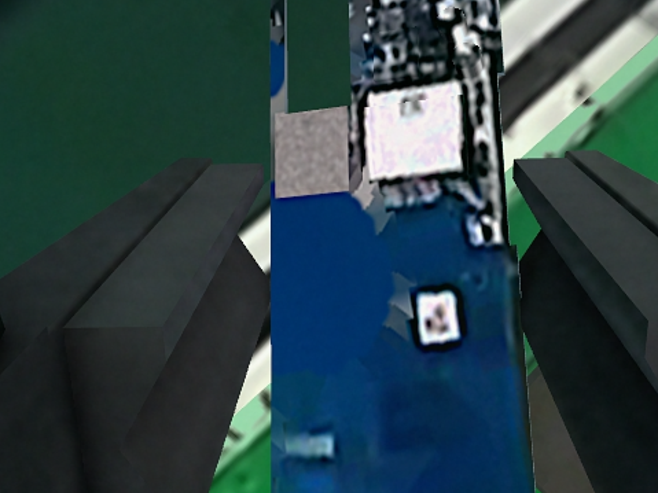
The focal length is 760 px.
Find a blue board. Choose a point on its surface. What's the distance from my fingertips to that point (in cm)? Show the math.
Where the fingertips would meet: pixel (388, 230), depth: about 11.2 cm
Blue board: pixel (421, 420), depth: about 10.5 cm
Ahead = object depth - fingertip depth = 10.5 - 11.2 = -0.7 cm
Right of the fingertips: about 0.4 cm
Down from the fingertips: about 2.6 cm
Distance = sqrt(ahead^2 + right^2 + down^2) = sqrt((-0.7)^2 + 0.4^2 + 2.6^2) = 2.7 cm
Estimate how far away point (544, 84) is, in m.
0.195
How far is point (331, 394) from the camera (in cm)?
10.9
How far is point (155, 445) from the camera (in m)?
0.065
